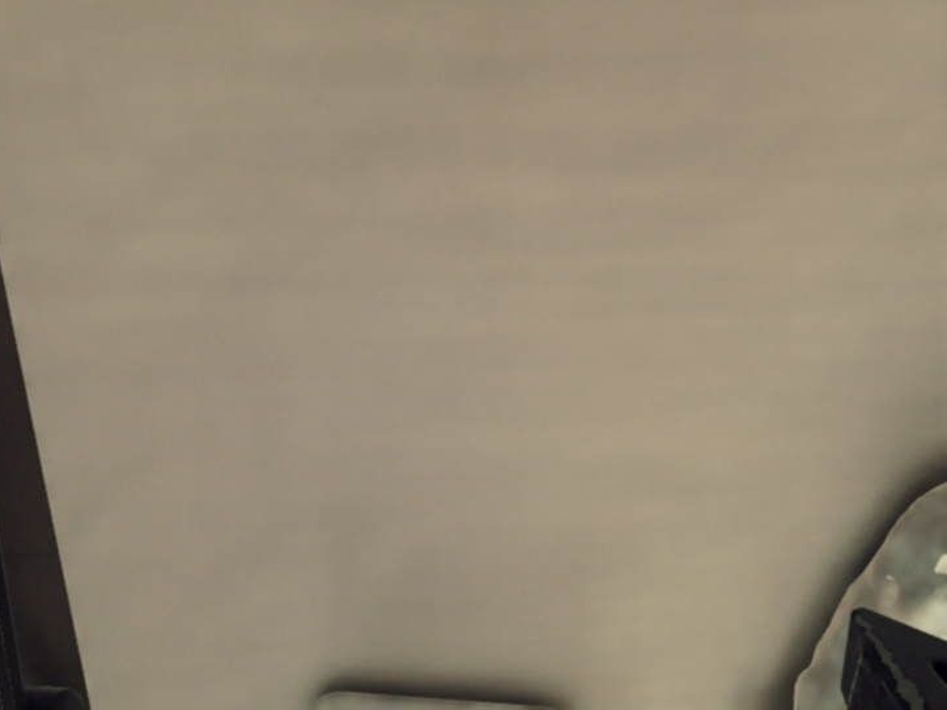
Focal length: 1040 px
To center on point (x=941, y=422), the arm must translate right.
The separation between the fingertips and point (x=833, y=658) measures twelve centimetres.
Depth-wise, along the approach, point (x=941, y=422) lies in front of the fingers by nine centimetres.
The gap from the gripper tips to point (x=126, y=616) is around twelve centimetres.
